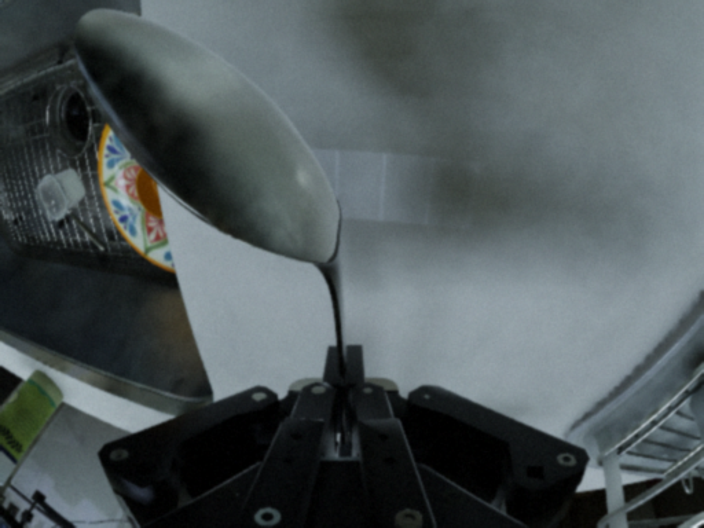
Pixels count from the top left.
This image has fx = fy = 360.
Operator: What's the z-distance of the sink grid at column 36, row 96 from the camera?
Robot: 377 millimetres
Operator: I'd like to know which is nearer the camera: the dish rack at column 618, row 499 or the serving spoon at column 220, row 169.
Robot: the serving spoon
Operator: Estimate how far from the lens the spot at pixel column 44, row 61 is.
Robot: 351 millimetres
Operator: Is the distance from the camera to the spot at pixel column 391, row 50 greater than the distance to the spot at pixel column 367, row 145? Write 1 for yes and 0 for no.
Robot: 0
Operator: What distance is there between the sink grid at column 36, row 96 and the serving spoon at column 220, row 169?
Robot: 646 millimetres
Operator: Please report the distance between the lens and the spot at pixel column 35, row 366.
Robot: 353 millimetres
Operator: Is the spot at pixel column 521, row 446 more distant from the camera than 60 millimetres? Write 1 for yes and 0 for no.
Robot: 1
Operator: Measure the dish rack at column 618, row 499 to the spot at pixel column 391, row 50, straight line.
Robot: 323 millimetres
